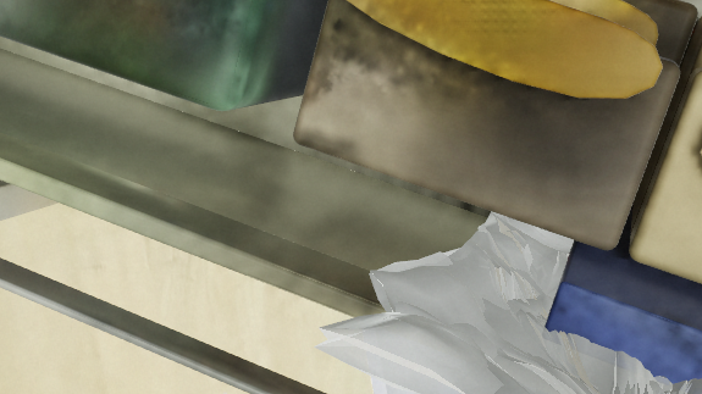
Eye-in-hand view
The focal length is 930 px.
- Is point column 504, row 188 more distant from the camera than 6 inches?
= yes
- Which is the closer of the two, point column 531, row 10 or point column 92, row 304?
= point column 92, row 304
- What depth would a depth sensor at the camera report for point column 147, row 337 in inches?
= 9.3
- distance from camera to point column 166, row 133 in inches?
= 17.0
- Camera-to-point column 318, row 140 range in inches?
= 13.4
